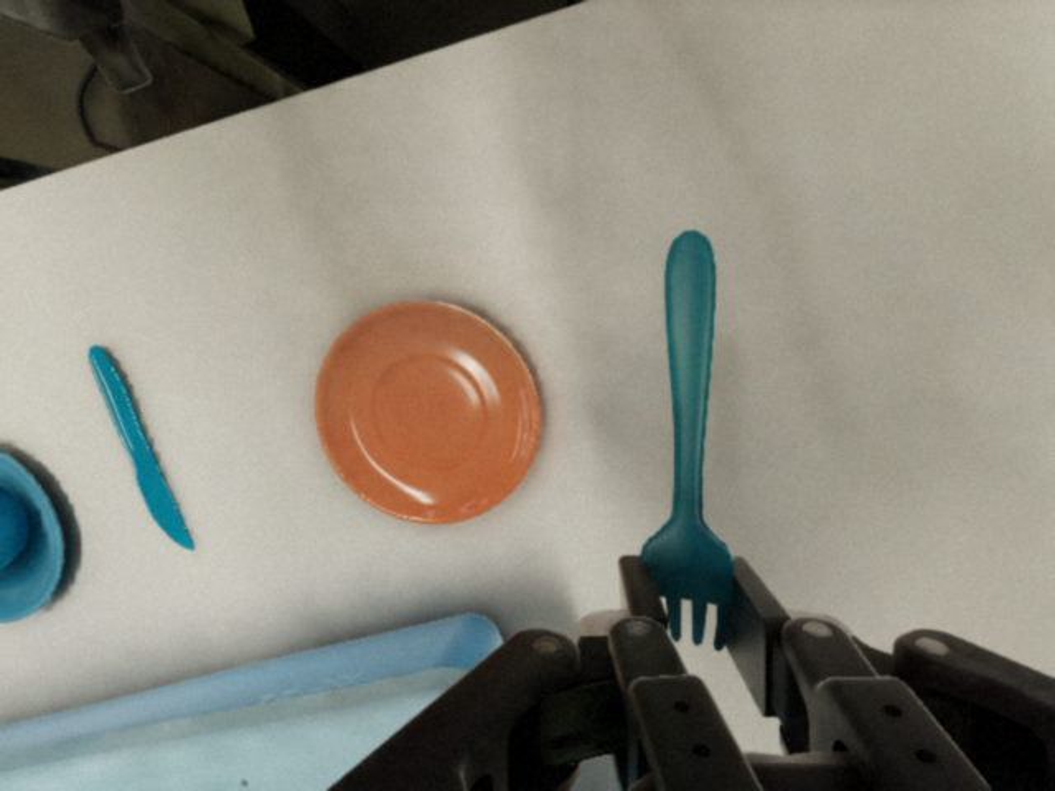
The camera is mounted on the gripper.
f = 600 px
the blue utensil at x=134, y=439 depth (cm):
28.5
the orange dish at x=388, y=422 grip opening (cm):
9.9
measured depth of the orange dish at x=388, y=422 (cm):
26.5
the blue toy fork distance from lens (cm):
15.2
